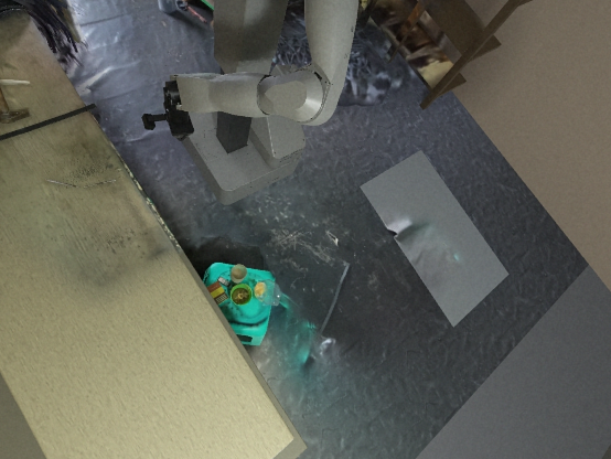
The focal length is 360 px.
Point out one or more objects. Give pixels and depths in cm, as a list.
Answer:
- hammer (6,117): 113.1 cm
- black strip (90,106): 123.2 cm

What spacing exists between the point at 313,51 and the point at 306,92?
0.083m

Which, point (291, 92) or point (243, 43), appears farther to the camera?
point (243, 43)

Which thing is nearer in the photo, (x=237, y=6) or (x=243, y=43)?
(x=237, y=6)

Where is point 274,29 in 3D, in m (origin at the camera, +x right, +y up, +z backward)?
(-0.103, 0.660, -1.194)

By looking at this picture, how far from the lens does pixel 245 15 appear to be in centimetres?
107.8

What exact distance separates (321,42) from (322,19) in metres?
0.041

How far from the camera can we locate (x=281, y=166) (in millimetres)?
1933

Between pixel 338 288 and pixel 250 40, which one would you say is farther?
pixel 338 288

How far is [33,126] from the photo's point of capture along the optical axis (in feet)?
3.818

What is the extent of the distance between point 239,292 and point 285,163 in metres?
0.758

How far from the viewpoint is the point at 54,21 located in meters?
1.416

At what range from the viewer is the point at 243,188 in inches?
73.97

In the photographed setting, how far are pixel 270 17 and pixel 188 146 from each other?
994 millimetres

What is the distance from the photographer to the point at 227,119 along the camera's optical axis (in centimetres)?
164.3

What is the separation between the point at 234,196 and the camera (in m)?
1.921

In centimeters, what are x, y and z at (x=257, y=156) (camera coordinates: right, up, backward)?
(-25.2, 38.8, -191.5)

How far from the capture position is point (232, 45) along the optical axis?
4.042ft
